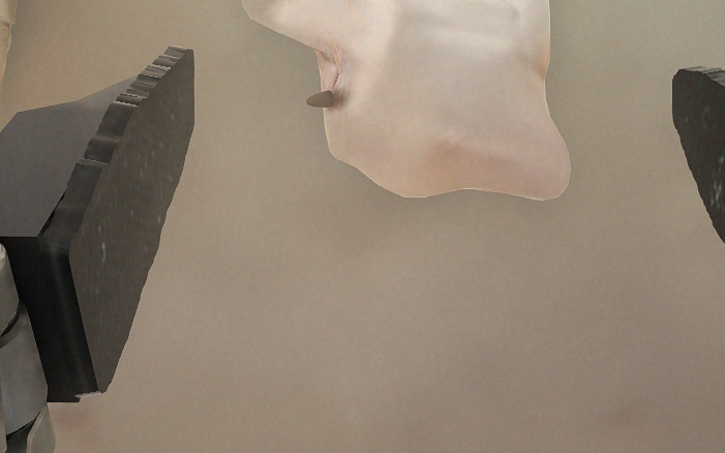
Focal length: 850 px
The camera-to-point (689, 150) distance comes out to 12.1 cm.
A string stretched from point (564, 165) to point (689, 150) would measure 2.2 cm.
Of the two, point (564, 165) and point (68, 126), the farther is point (564, 165).
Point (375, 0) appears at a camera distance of 14.4 cm.
